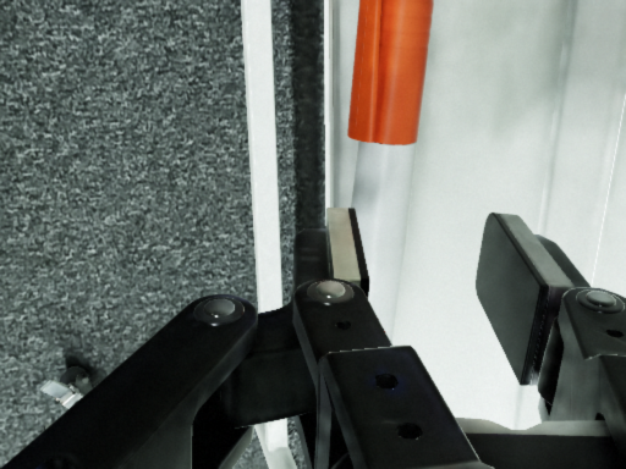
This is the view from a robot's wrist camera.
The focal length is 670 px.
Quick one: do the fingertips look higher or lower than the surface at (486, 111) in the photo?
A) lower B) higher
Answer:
A
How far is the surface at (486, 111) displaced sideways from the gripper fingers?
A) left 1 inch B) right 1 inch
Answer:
B
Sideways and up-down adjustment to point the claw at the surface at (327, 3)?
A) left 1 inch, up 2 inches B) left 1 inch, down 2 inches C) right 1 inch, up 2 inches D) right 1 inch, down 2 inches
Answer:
A
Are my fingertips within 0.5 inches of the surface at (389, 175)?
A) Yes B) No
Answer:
B
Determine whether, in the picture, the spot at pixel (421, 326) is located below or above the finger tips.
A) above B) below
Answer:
B
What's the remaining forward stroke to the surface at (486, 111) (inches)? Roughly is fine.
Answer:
2 inches
